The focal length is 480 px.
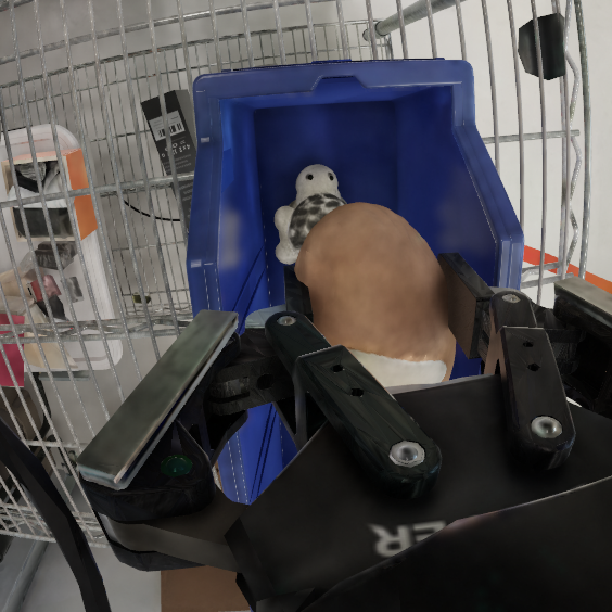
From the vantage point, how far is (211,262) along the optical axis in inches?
7.13

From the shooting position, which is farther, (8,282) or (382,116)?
(8,282)

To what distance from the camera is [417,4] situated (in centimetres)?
51.8

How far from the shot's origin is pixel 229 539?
0.243 ft

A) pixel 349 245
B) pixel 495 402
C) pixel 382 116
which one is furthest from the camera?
pixel 382 116

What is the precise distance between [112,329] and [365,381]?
1.011ft

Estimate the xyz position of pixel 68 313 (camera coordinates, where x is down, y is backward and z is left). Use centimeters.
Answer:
(2.5, -79.9, 42.7)

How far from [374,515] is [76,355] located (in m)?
0.89

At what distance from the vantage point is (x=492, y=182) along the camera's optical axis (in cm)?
19.8

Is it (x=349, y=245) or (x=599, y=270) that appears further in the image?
(x=599, y=270)

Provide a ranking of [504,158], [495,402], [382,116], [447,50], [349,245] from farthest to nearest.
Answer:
[504,158]
[447,50]
[382,116]
[349,245]
[495,402]

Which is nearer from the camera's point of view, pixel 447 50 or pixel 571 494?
pixel 571 494

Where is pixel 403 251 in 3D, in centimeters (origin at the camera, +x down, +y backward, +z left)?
(-1.6, -14.4, -3.0)

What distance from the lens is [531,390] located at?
0.283 ft

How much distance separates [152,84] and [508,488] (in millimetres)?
1018

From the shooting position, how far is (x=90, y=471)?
0.242 feet

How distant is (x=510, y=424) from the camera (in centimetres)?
8.2

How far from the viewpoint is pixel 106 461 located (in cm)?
7.5

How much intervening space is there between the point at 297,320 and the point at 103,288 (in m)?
0.73

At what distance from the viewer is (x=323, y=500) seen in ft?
0.25

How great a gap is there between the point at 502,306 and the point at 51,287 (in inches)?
28.66

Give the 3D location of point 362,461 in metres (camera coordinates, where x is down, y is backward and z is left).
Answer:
(0.027, -0.079, -0.010)

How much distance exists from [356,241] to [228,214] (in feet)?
0.33
